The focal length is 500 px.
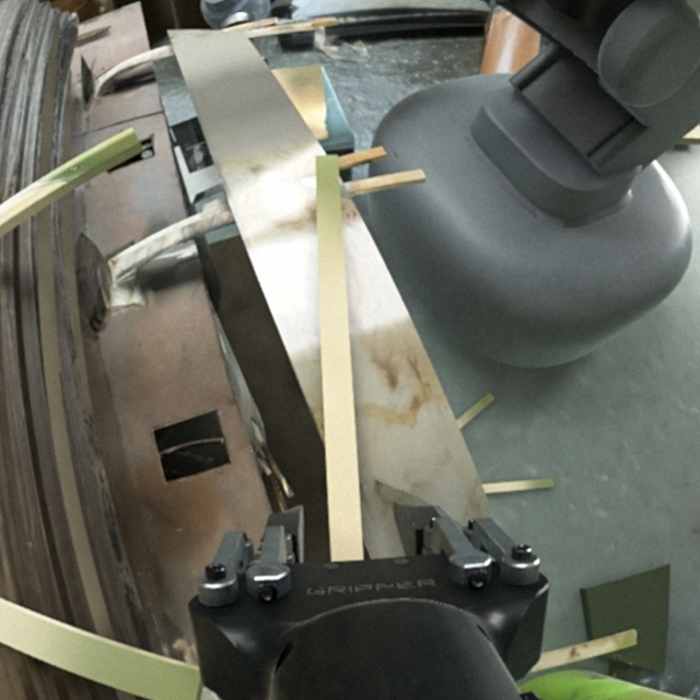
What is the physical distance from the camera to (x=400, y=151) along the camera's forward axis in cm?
75.1

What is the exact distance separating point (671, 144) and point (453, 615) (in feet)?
2.80

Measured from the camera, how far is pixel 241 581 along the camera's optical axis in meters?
0.12

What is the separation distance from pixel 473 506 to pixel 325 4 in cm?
143.7

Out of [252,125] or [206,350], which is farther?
[252,125]

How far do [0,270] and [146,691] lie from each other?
0.21m

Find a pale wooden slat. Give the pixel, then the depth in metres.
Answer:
(337, 393), 0.244 metres

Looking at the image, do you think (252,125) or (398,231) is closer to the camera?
(252,125)

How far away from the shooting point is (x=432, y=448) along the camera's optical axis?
245 mm

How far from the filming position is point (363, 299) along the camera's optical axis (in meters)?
0.27

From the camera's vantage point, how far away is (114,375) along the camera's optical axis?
0.29m

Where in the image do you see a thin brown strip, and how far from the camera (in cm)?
(82, 536), 17.6 cm

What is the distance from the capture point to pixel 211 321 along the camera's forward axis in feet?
1.02

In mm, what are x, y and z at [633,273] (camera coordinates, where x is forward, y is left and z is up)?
(679, -430, 126)

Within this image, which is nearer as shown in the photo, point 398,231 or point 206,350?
point 206,350

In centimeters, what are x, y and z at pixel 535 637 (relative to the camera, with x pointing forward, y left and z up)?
(10.6, -4.8, -7.1)

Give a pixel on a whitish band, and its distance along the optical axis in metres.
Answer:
(124,268), 0.308 metres

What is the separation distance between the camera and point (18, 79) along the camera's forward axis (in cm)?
27.9

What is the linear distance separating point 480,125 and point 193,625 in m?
0.78

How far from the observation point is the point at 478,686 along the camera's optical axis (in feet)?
0.19
